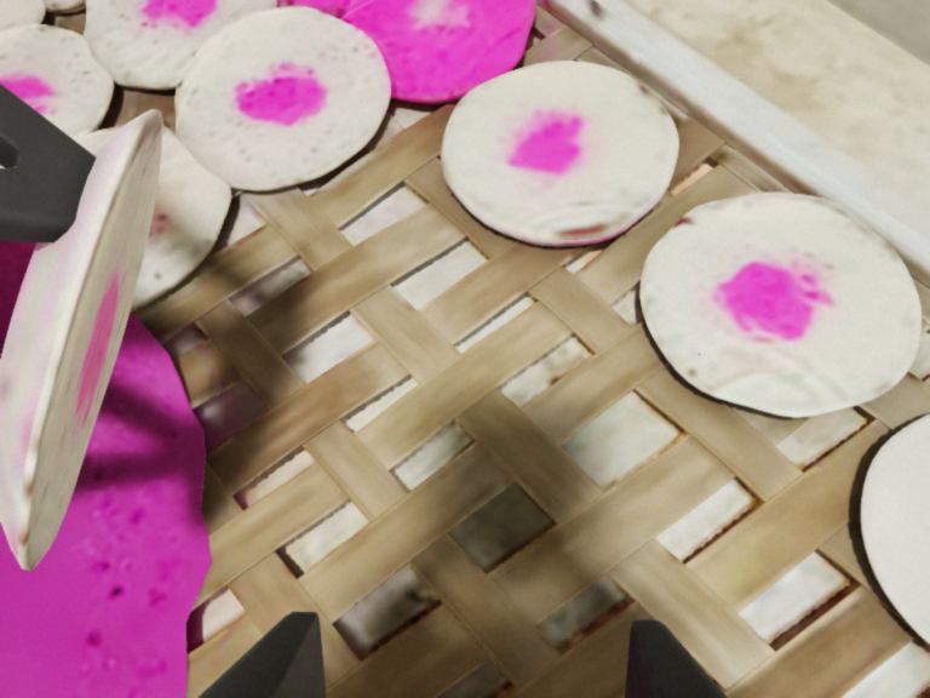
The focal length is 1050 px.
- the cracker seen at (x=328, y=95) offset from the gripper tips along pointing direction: 31 centimetres
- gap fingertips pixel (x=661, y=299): 23 centimetres
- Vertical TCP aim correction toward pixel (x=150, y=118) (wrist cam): up
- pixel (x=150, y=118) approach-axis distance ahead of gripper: 9 centimetres
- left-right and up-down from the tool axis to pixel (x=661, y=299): 5 centimetres right and 6 centimetres down
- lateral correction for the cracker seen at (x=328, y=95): left
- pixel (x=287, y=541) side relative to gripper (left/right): left
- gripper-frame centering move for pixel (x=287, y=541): 6 centimetres left and 11 centimetres down
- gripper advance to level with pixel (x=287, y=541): 17 centimetres
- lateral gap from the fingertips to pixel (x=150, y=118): 6 centimetres left
